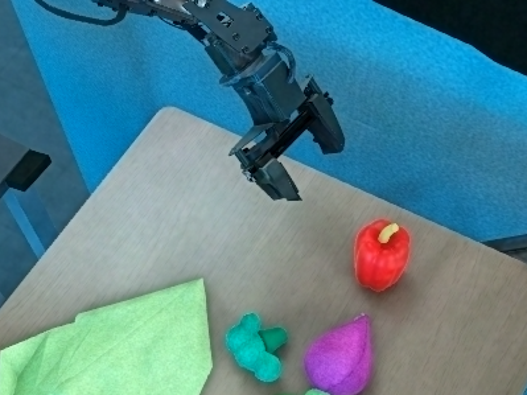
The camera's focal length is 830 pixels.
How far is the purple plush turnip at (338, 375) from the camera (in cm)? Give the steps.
Physical span ~ 5.1 cm
Edge pixels: (305, 370), (368, 381)
Apparent span = sqrt((368 - 305)**2 + (381 - 370)**2) = 64 px
Distance from the camera = focal length * physical span / apparent span = 830 * 5.1 / 64 = 66.1 cm
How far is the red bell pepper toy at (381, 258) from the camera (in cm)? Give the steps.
Physical span ~ 6.3 cm
Edge pixels: (381, 219), (381, 290)
Apparent span = 290 - 219 = 71 px
Distance from the camera = focal length * physical span / apparent span = 830 * 6.3 / 71 = 73.6 cm
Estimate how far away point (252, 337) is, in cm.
69.3
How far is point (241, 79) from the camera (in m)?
0.632
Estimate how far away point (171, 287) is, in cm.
75.7
